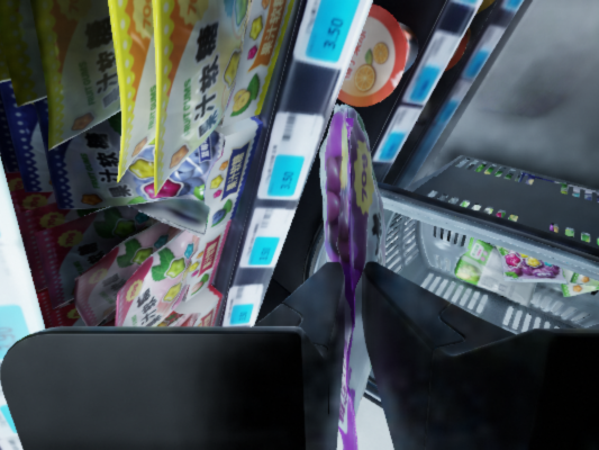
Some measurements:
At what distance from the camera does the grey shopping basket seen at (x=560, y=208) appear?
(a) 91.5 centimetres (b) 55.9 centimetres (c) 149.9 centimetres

b

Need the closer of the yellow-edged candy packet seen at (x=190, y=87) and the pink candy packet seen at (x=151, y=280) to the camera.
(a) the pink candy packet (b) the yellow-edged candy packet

b

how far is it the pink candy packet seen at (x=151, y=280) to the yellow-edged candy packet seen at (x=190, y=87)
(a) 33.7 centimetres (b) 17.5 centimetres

b

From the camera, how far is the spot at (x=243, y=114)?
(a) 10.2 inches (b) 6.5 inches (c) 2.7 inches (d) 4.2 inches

a

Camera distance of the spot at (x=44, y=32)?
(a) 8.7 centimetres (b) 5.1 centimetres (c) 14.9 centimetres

c

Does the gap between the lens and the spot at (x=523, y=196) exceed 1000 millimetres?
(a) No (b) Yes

a

